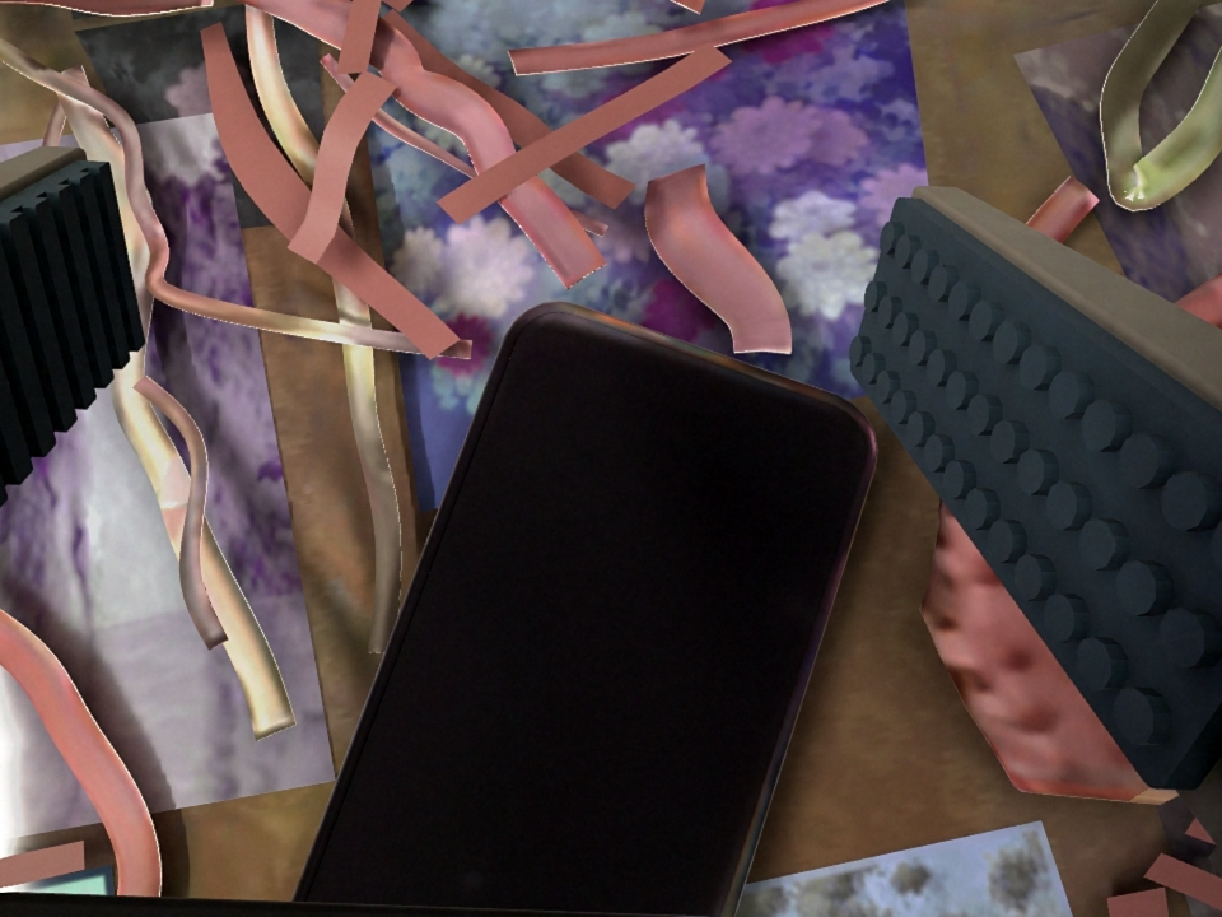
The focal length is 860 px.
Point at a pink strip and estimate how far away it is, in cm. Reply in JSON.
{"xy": [43, 676], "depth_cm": 18.2}
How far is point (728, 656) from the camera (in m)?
0.169
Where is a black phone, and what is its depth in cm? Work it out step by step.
Position in the image: (610, 661)
Edge pixels: (407, 593), (794, 727)
Apparent span = √((794 - 407)² + (727 - 593)²) = 410 px
Real span ≈ 8.0 cm
Distance = focal length × real span / apparent span = 860 × 8.0 / 410 = 16.8 cm
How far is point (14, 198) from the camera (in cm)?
7.2
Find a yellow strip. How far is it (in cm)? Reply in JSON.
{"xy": [1184, 148], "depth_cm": 18.5}
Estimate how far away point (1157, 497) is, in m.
0.049
